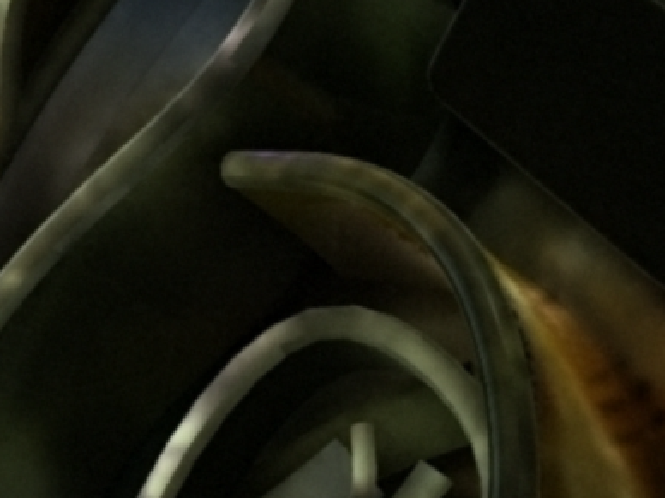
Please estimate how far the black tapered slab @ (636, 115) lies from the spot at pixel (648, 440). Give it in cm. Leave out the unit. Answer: 4
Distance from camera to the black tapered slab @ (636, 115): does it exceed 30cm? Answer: no
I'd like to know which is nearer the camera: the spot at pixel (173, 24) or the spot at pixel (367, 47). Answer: spot at pixel (367, 47)
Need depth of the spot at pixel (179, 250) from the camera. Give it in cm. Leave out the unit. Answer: 22
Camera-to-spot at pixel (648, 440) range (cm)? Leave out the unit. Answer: 20
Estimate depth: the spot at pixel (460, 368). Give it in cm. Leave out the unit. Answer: 19
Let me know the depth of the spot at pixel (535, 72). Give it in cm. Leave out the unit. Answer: 21
